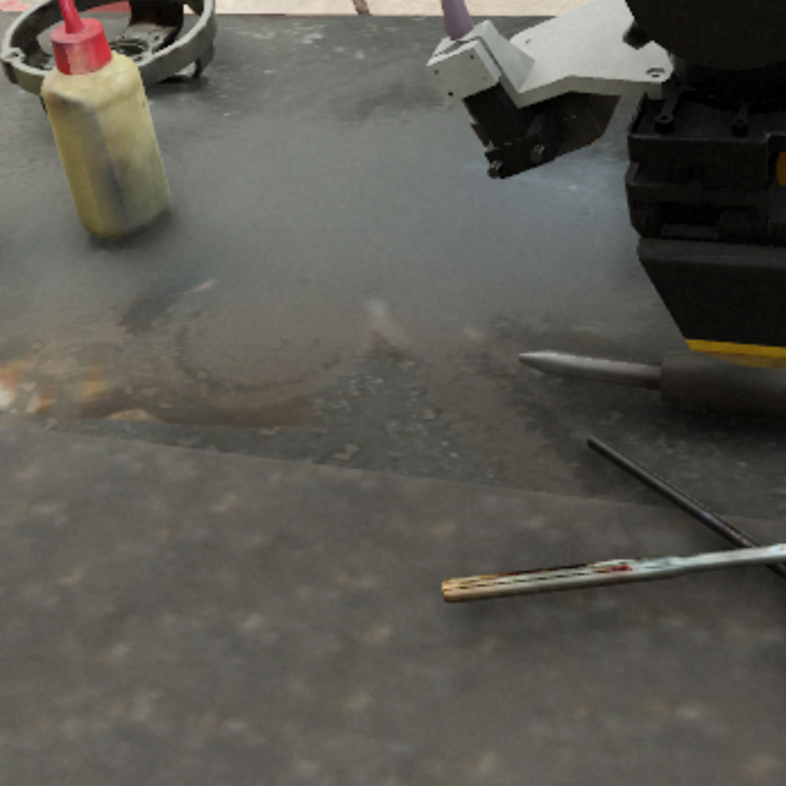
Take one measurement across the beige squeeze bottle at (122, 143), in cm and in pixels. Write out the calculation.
Physical size ≈ 4.2 cm
Edges: (61, 160), (156, 135)
Size in pixels = sqrt((156 - 61)^2 + (160 - 135)^2) = 98 px
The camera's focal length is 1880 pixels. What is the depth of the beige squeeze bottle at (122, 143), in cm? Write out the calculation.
Distance from the camera = focal length * physical size / size in pixels = 1880 * 4.2 / 98 = 80.6 cm
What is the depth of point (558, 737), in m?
0.560
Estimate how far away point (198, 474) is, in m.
0.687
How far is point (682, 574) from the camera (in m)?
0.588
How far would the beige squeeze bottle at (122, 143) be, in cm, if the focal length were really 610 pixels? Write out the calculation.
Distance from the camera = focal length * physical size / size in pixels = 610 * 4.2 / 98 = 26.1 cm
